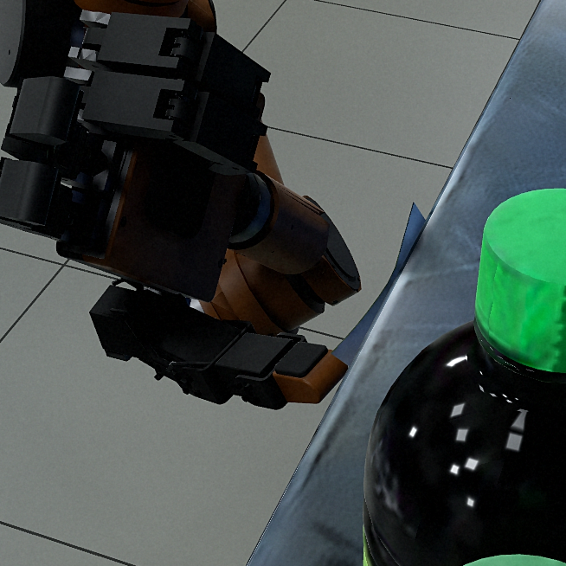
Q1. What's the camera depth reading for the spot at pixel x=270, y=359? In meters, please. Answer in a sentence.
A1. I'd say 0.668m.

Q2. Depth of the spot at pixel x=443, y=436 from the viewer? In meters, please. Answer in a sentence.
A2. The depth is 0.252m.

Q3. How do the spot at pixel x=192, y=354 and the spot at pixel x=414, y=423 compare, which is closer to the camera? Answer in a sentence.
A3. It's the spot at pixel x=414, y=423.

Q4. I want the one farther from the camera, the spot at pixel x=434, y=399 or the spot at pixel x=286, y=356. Tell me briefly.
A4. the spot at pixel x=286, y=356

Q5. what is distance of the spot at pixel x=447, y=421 to the camera
In meters, please. Tell me briefly.
A5. Estimated at 0.253m.

